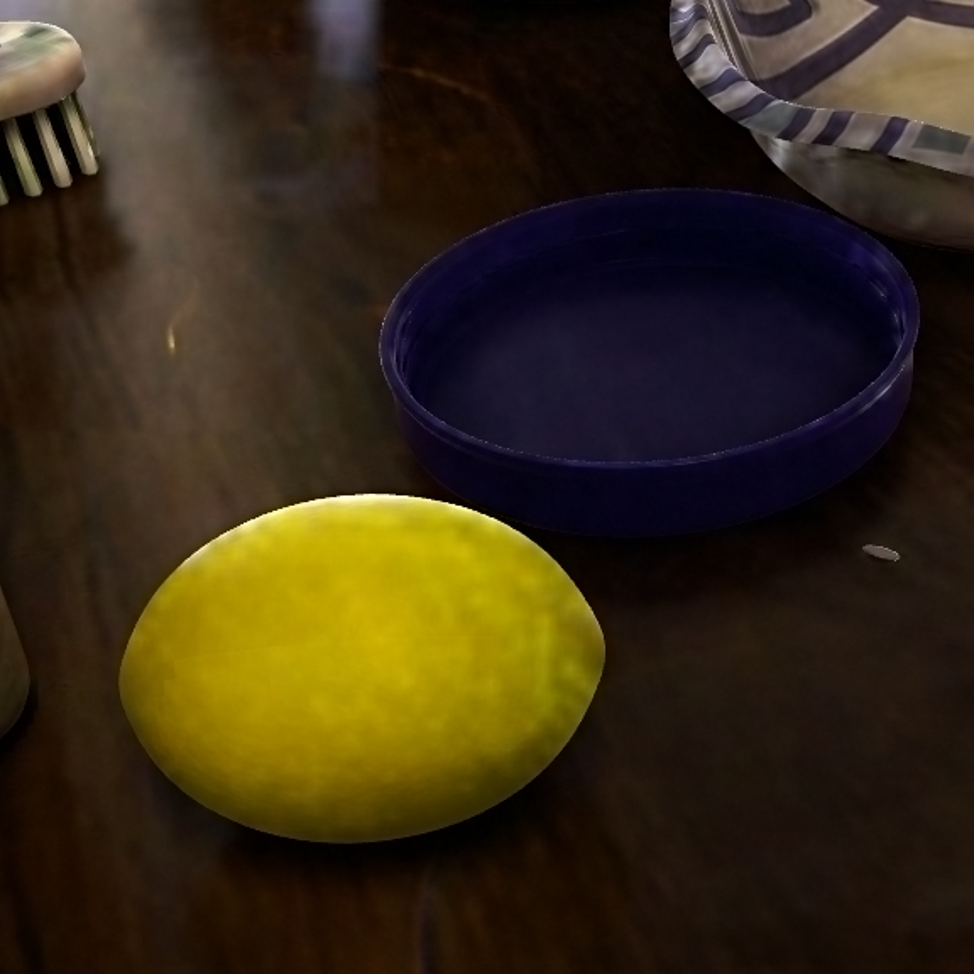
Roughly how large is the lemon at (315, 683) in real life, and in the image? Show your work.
True size ≈ 5.8 cm
Edges: (140, 742), (581, 595)
Apparent size = √((581 - 140)² + (742 - 595)²) = 465 px
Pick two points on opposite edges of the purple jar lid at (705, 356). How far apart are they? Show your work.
True size ≈ 9.2 cm
Edges: (390, 388), (916, 336)
Apparent size = √((916 - 390)² + (388 - 336)²) = 529 px
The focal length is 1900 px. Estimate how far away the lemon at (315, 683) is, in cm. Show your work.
Depth = focal length × true size / apparent size = 1900 × 5.8 / 465 = 23.7 cm
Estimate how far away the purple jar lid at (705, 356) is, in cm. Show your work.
Depth = focal length × true size / apparent size = 1900 × 9.2 / 529 = 33.0 cm
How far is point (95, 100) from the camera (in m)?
0.46
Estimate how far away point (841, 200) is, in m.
0.37
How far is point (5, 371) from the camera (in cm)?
36.1
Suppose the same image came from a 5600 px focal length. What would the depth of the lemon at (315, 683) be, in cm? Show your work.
Depth = focal length × true size / apparent size = 5600 × 5.8 / 465 = 69.8 cm
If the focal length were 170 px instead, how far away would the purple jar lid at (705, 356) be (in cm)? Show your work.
Depth = focal length × true size / apparent size = 170 × 9.2 / 529 = 3.0 cm
